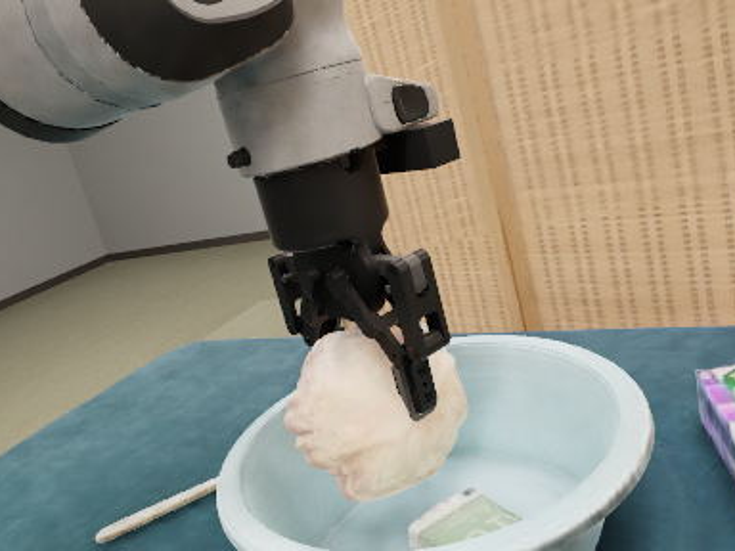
**Question:** Estimate the true distance between the spot at [211, 542] and the white toothbrush seen at [188, 496].
**Answer:** Approx. 67 mm.

**Question:** Tell me the distance from the camera to the spot at [492, 291].
**Answer:** Approx. 1454 mm.

**Question:** From this vantage point, how far off is the white toothbrush seen at [188, 496]?
**Answer:** Approx. 560 mm.

